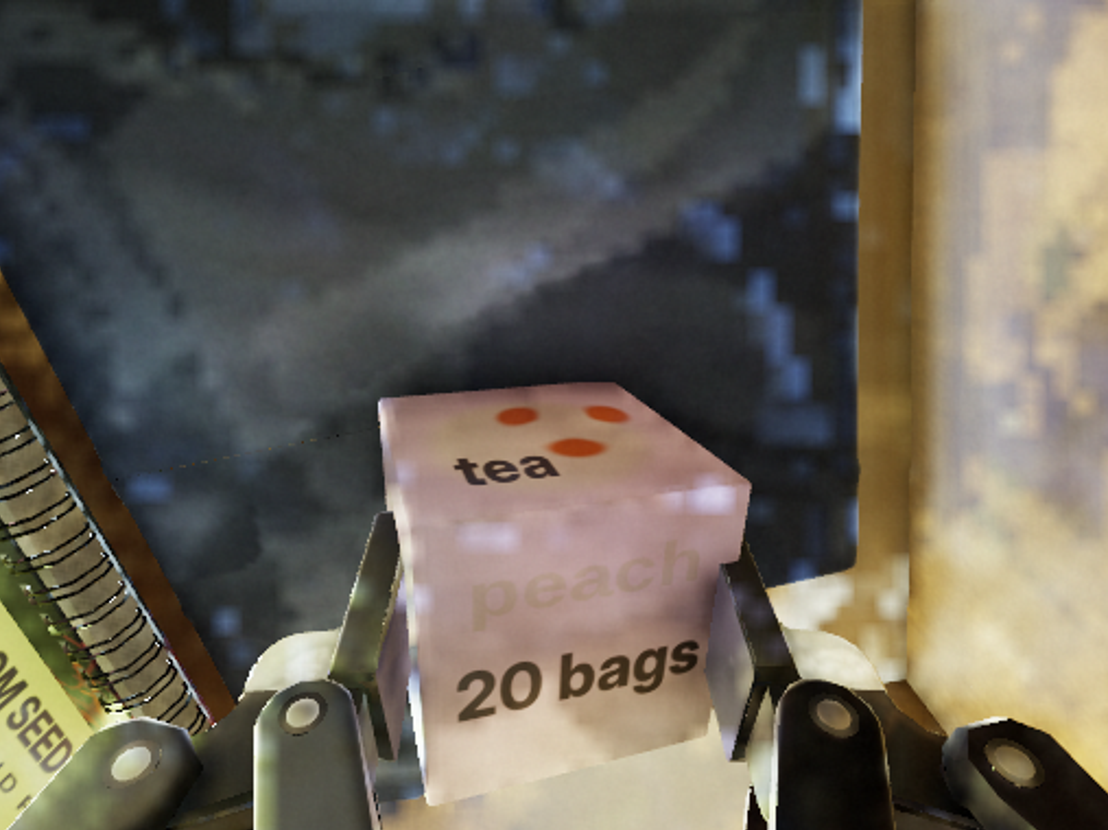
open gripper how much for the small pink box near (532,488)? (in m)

0.050 meters

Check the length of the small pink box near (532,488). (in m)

0.073 meters

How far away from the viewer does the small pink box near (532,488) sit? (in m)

0.096 meters

